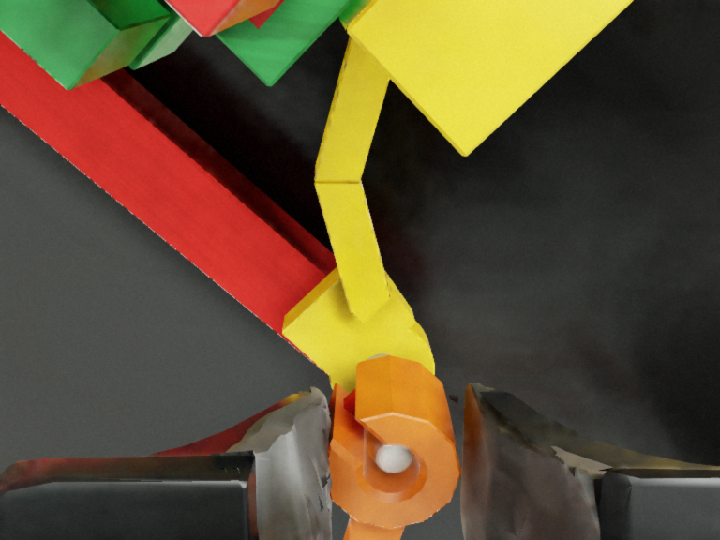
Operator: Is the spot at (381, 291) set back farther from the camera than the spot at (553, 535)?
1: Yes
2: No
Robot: 1: Yes
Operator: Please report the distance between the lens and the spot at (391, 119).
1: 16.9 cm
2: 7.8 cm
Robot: 1: 16.9 cm
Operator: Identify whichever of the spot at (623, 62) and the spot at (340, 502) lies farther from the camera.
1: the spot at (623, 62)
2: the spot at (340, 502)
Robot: 1: the spot at (623, 62)
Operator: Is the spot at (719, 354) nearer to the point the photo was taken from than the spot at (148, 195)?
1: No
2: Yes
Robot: 1: No
